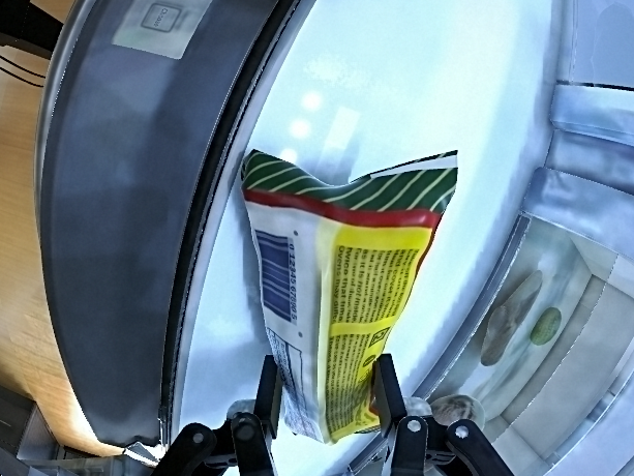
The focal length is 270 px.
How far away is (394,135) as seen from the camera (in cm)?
11.8

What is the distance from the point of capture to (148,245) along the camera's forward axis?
0.14m

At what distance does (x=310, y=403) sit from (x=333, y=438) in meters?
0.04

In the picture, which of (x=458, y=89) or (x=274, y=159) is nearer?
(x=274, y=159)

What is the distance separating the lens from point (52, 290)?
0.407 ft

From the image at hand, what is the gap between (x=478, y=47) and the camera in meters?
0.11

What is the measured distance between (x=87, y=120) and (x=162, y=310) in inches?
5.01

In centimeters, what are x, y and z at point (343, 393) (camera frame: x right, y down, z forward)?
(1.1, 6.7, 10.5)

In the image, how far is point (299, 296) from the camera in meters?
0.09

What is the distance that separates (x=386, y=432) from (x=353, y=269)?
0.250 ft

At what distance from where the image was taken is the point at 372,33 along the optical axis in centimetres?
9.7

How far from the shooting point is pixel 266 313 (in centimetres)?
10.3

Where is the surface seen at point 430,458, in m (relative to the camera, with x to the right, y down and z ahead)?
(0.045, 0.087, 0.077)

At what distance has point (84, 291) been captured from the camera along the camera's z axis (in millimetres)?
134

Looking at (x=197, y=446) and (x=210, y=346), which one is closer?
(x=197, y=446)

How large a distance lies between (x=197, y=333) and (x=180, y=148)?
97 millimetres

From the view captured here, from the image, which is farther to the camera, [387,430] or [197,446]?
[387,430]
